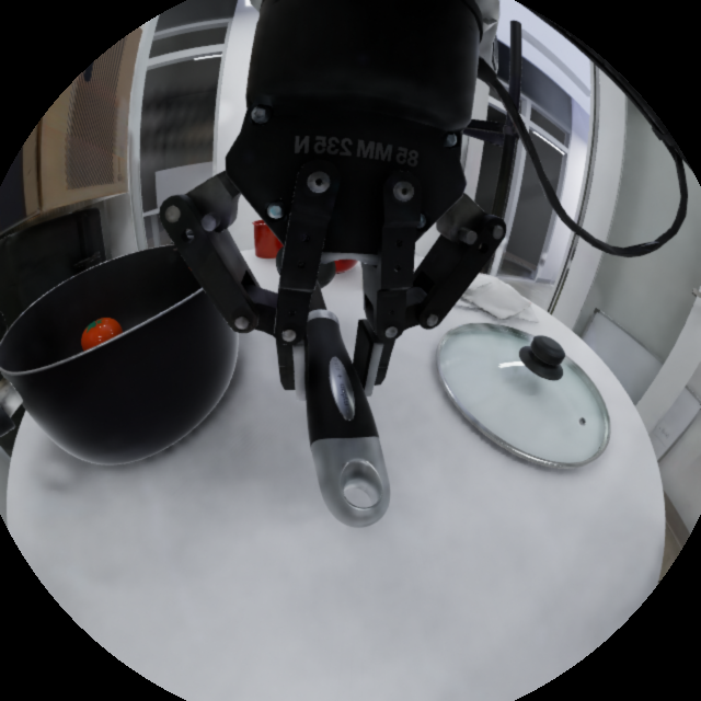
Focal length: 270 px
How far back from the lens is the white towel @ <503, 307>? Report lengths in millimeters. 403 millimeters
I want to know how far the point at <322, 401> is from the camera. Report lengths in millimeters. 110 millimeters
What's the depth to the black serving spoon @ <355, 463>? Report lengths in millimeters. 90 millimeters
